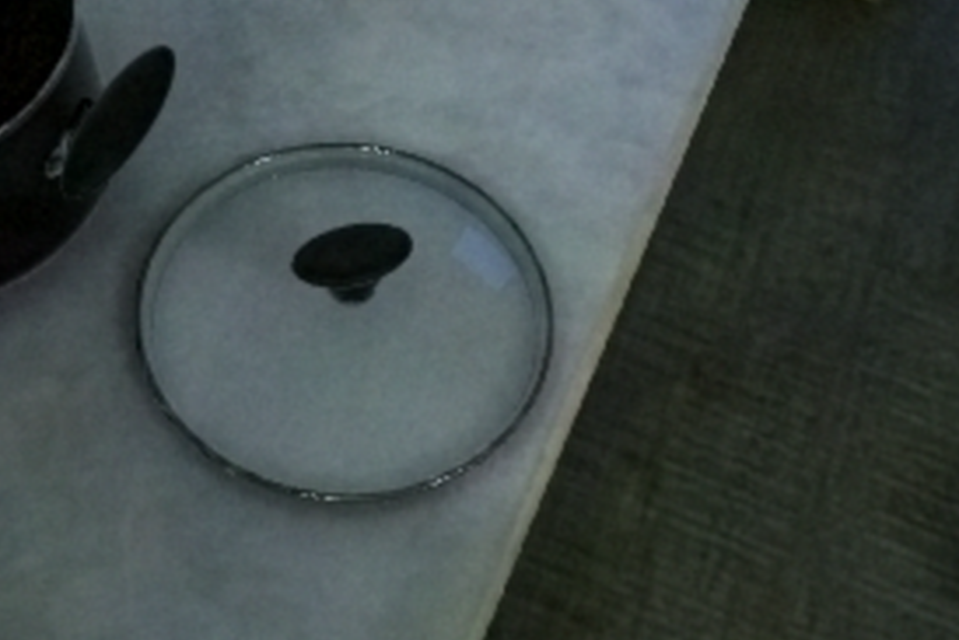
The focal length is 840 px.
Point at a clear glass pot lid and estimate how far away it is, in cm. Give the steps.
Location: (397, 285)
Opposite edges: (133, 323), (553, 323)
Size in the image = 553 - 133 = 420 px
Real size ≈ 23.1 cm
Distance = focal length × real size / size in the image = 840 × 23.1 / 420 = 46.2 cm
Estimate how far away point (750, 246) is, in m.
1.120
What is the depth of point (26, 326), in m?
0.463
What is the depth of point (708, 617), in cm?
89.0
